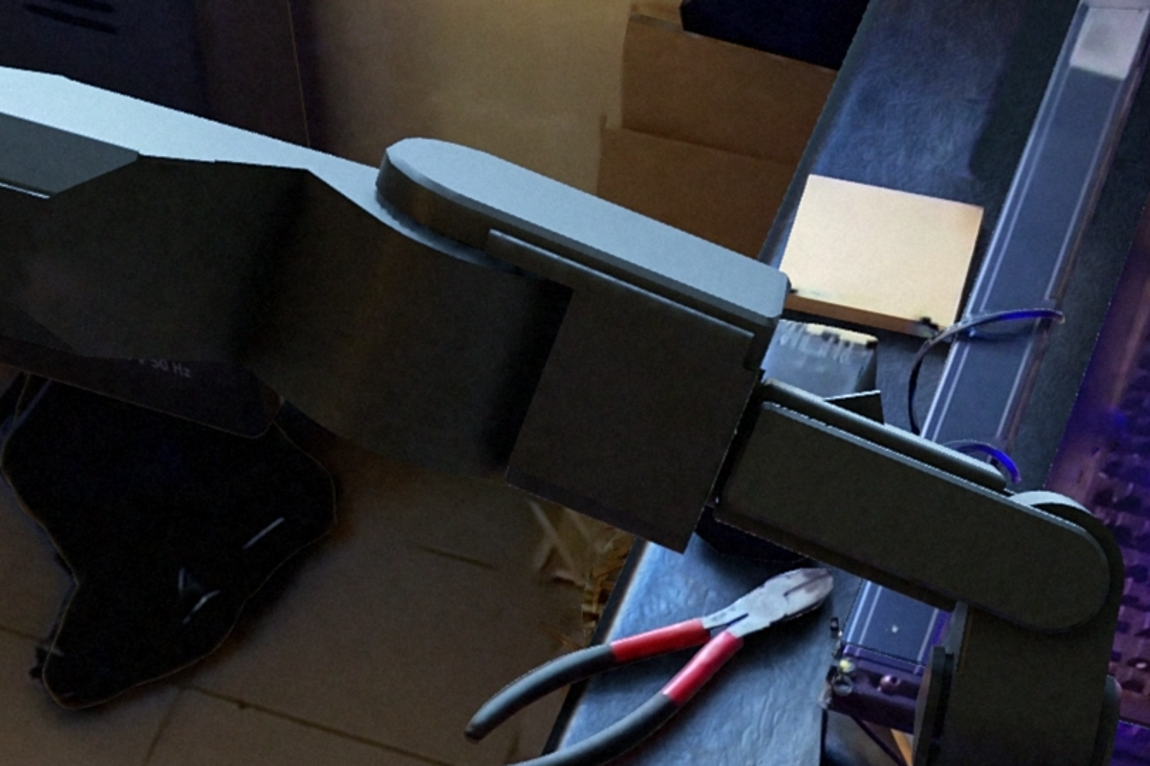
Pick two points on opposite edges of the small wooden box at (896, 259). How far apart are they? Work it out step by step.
True size ≈ 9.5 cm
Endpoints: (788, 237), (969, 275)
Apparent size = √((969 − 788)² + (275 − 237)²) = 185 px
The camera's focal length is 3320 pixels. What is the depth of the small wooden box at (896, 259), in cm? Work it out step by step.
Distance = focal length × true size / apparent size = 3320 × 9.5 / 185 = 170.5 cm
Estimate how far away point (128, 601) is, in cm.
249.3
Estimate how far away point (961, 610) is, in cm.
130.7
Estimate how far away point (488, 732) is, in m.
1.552
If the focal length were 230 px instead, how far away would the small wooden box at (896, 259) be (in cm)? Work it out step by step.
Distance = focal length × true size / apparent size = 230 × 9.5 / 185 = 11.8 cm
